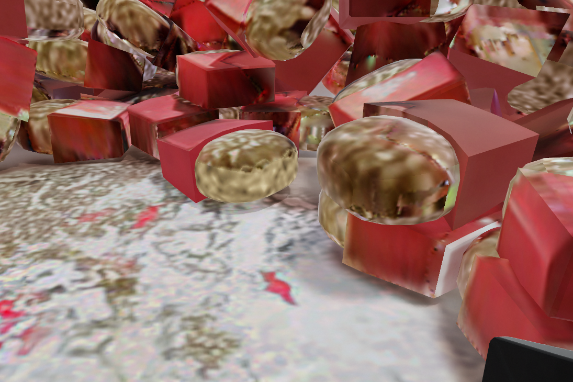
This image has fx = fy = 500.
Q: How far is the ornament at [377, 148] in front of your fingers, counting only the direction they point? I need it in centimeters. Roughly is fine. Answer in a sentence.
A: Ignoring sideways offset, the ornament at [377, 148] is ahead of the fingertips along the tool axis by 15 centimeters.
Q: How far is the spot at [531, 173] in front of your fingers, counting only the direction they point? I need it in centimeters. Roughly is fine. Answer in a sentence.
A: Ignoring sideways offset, the spot at [531, 173] is ahead of the fingertips along the tool axis by 11 centimeters.
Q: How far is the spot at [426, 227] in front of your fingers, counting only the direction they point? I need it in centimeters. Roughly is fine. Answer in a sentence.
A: Ignoring sideways offset, the spot at [426, 227] is ahead of the fingertips along the tool axis by 14 centimeters.
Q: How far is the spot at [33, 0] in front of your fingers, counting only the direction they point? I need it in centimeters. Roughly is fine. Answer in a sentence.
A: Ignoring sideways offset, the spot at [33, 0] is ahead of the fingertips along the tool axis by 30 centimeters.
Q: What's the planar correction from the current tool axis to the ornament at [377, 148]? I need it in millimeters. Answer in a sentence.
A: To center the ornament at [377, 148] on the tool axis, the gripper moves 63 millimeters to the right and 16 millimeters up.
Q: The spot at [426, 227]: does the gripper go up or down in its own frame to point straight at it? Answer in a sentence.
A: In the gripper's frame, the vertical direction toward the spot at [426, 227] is down.
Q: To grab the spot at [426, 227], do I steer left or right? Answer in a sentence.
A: The lateral correction needed for the spot at [426, 227] is to the right.
